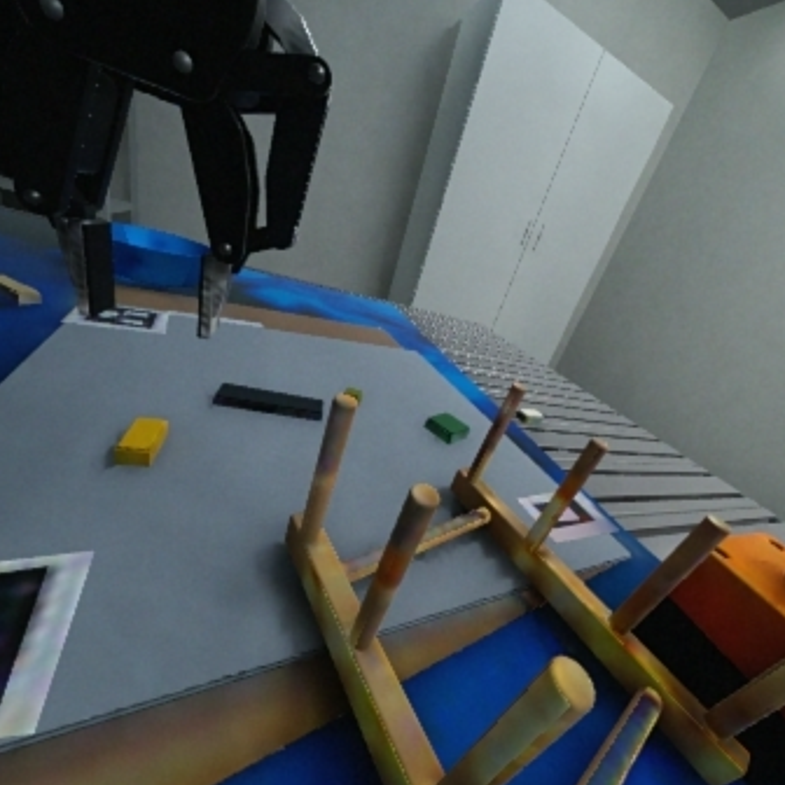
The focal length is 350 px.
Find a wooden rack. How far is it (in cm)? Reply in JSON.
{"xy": [559, 697], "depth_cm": 6.5}
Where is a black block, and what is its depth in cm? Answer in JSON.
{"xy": [225, 396], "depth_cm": 26.4}
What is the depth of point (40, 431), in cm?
19.4
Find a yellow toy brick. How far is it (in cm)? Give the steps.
Location: (141, 438)
Endpoints: (129, 464), (152, 418)
Size in the image = sqrt((152 - 129)**2 + (464 - 418)**2) = 51 px
Physical size ~ 3.1 cm
Depth = focal length * physical size / size in the image = 350 * 3.1 / 51 = 21.3 cm
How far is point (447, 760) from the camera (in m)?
0.127
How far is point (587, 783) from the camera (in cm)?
12.1
